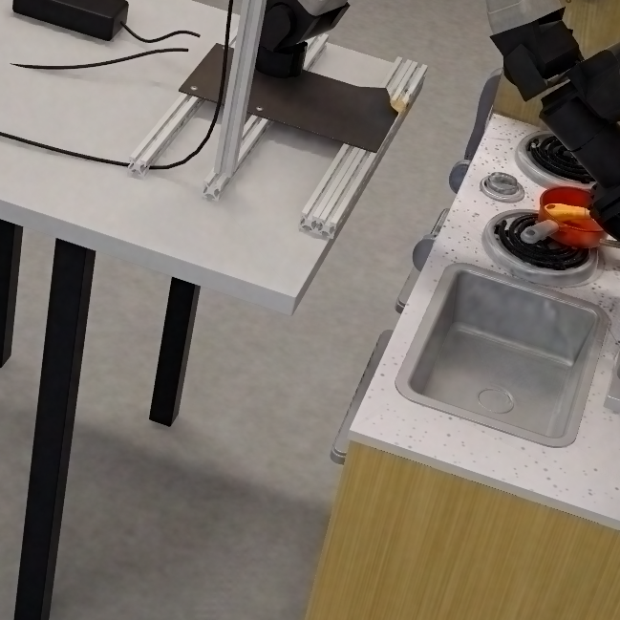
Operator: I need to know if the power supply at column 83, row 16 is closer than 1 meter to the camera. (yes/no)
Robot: No.
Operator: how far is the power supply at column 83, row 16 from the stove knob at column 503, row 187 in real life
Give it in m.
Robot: My estimate is 0.5 meters.
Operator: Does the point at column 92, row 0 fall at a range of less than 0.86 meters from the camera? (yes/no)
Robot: No.
